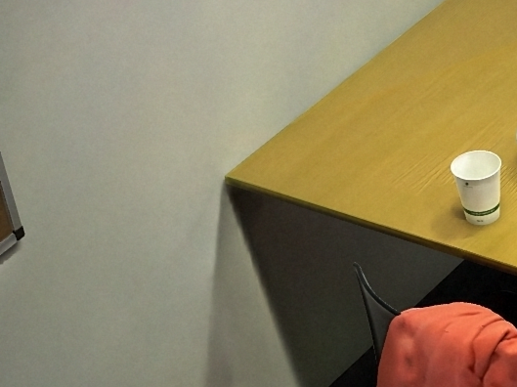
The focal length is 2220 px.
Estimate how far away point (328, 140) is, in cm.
418.3
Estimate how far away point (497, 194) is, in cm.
388.0
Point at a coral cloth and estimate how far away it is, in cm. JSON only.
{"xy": [434, 364], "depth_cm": 351.1}
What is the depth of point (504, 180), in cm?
400.9
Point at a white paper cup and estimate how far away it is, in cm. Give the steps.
Pixel: (481, 187)
Opposite edges: (475, 150), (475, 224)
Size in the image = 224 − 150 = 74 px
Physical size ≈ 13.0 cm
Depth = focal length × physical size ÷ size in the image = 2220 × 13.0 ÷ 74 = 390.0 cm
